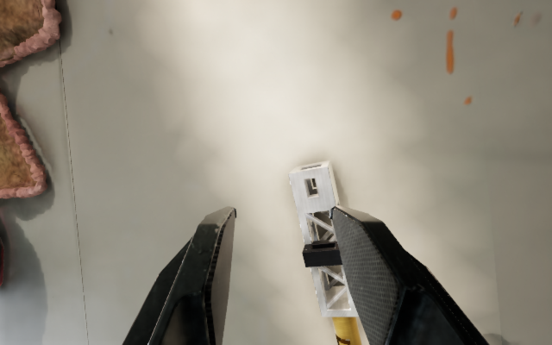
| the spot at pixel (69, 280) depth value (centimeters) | 24.2 |
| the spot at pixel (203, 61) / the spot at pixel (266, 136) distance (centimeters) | 6.4 |
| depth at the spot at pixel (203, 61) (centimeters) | 15.9 |
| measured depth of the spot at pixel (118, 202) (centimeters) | 20.3 |
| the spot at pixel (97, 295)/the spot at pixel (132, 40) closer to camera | spot at pixel (132, 40) |
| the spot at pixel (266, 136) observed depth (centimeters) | 15.7 |
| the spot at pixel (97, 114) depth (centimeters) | 19.1 |
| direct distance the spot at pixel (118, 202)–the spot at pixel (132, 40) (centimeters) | 12.5 |
